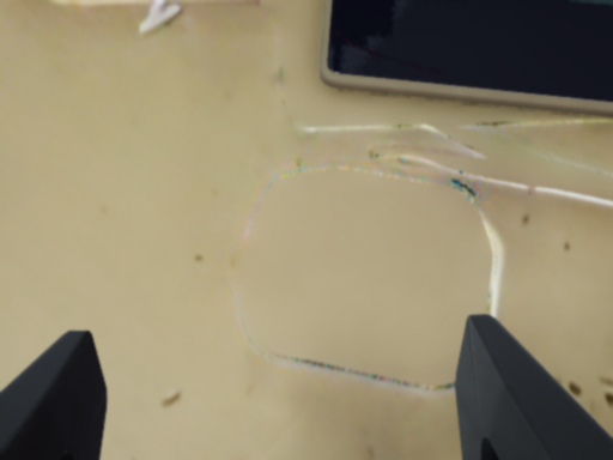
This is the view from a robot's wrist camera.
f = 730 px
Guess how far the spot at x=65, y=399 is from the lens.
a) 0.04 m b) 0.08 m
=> b
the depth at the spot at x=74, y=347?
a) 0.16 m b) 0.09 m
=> b
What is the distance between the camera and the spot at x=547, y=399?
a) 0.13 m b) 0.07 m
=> b
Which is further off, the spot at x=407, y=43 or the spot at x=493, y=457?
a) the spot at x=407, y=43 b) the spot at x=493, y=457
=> a
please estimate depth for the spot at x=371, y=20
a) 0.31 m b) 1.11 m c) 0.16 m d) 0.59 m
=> a
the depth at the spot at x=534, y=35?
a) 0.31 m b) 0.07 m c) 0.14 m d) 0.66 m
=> a
